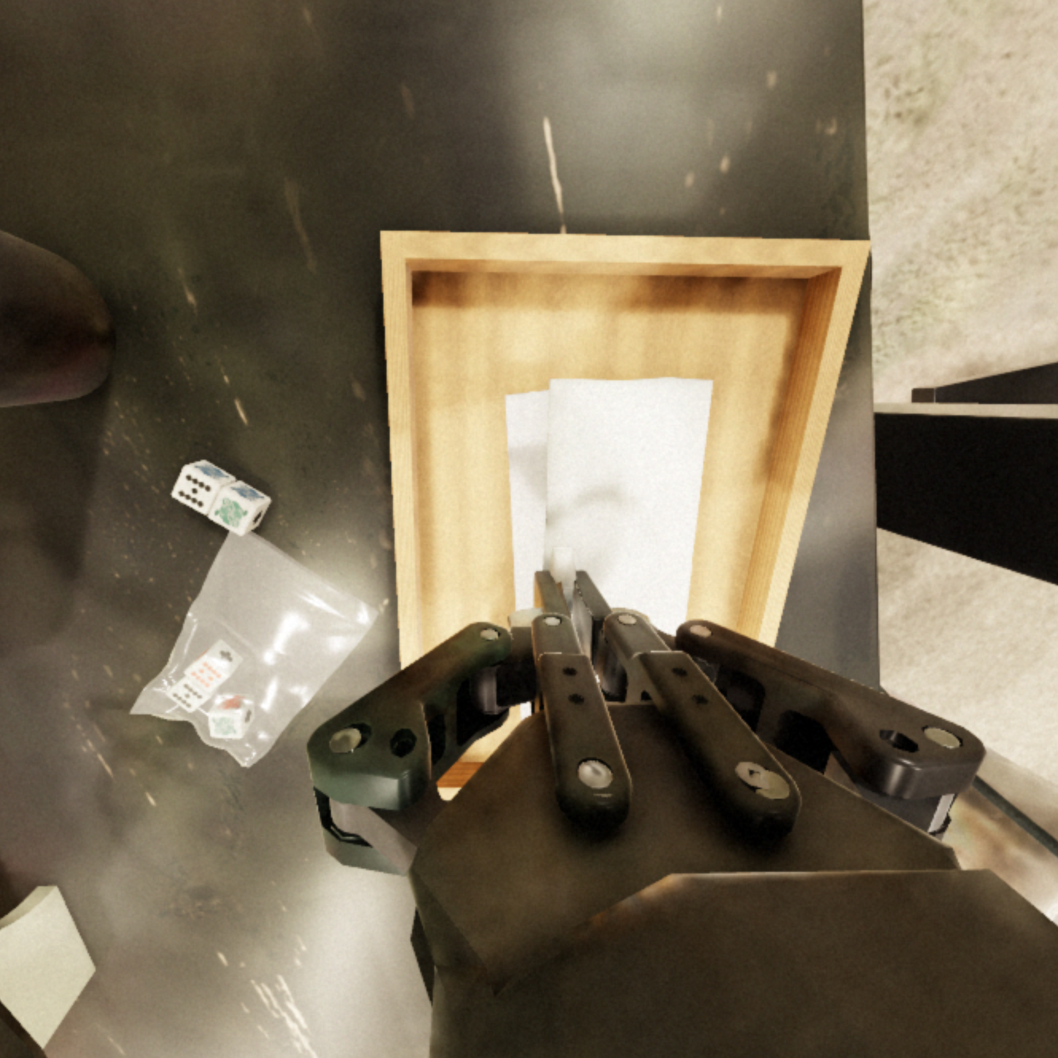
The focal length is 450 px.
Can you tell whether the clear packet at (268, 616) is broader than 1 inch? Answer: Yes.
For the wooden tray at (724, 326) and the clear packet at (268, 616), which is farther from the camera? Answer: clear packet
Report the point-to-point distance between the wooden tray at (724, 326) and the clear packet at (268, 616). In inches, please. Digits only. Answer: 9.1
